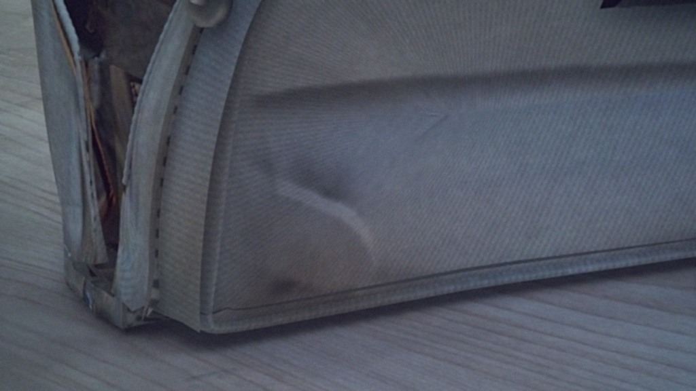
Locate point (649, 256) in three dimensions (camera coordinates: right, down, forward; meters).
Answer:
(0.065, 0.013, 0.476)

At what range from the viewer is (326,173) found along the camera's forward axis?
1.353 ft

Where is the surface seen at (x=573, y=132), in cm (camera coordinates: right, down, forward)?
(4.5, -1.3, 43.6)

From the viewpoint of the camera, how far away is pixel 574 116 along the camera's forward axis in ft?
1.421

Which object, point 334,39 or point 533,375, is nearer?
point 334,39

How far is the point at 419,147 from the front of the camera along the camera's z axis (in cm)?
41.8

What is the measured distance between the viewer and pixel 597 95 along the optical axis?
0.432 meters

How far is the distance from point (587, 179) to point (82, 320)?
0.106 meters

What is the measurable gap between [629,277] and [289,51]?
0.396ft

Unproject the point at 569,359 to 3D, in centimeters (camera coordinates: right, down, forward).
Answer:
(4.3, 3.2, 42.8)

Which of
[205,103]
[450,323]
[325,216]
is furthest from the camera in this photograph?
[450,323]

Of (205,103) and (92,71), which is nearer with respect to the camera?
(205,103)

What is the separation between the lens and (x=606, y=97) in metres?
0.434

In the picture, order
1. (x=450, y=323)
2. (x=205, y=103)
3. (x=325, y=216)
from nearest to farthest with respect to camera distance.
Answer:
1. (x=205, y=103)
2. (x=325, y=216)
3. (x=450, y=323)

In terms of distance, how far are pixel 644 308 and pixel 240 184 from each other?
101 mm

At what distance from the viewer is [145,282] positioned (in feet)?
1.375

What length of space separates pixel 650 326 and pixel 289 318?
0.247ft

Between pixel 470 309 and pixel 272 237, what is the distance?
2.26 inches

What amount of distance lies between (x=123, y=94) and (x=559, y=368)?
102 mm

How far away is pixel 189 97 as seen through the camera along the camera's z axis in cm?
39.2

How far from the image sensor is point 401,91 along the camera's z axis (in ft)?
1.337

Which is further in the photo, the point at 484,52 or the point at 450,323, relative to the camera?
the point at 450,323

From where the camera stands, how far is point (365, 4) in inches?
15.27
